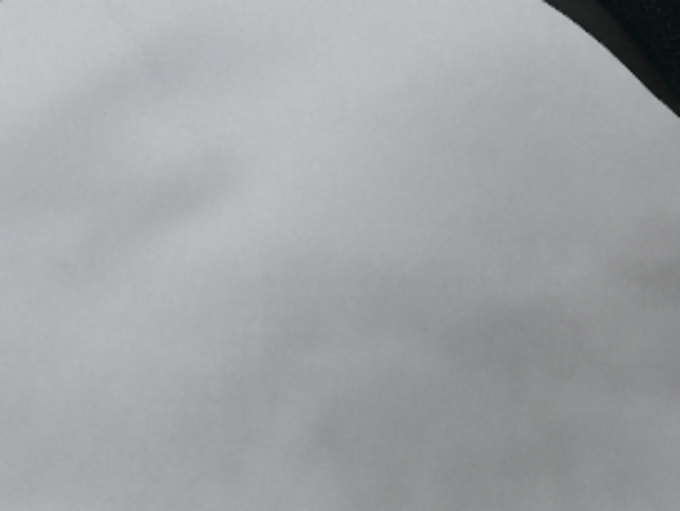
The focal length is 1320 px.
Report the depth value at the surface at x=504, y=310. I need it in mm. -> The depth at the surface at x=504, y=310 is 315 mm.
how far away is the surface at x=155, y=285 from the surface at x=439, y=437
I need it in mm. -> The 3D distance between the surface at x=439, y=437 and the surface at x=155, y=285 comes to 147 mm.
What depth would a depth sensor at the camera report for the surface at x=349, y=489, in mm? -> The z-distance from the camera to the surface at x=349, y=489 is 293 mm.
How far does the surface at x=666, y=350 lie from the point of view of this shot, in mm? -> The camera sees the surface at x=666, y=350 at a depth of 276 mm.
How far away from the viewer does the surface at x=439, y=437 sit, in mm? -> As far as I can tell, the surface at x=439, y=437 is 292 mm from the camera.
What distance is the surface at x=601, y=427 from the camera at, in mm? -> Looking through the camera, the surface at x=601, y=427 is about 268 mm away.
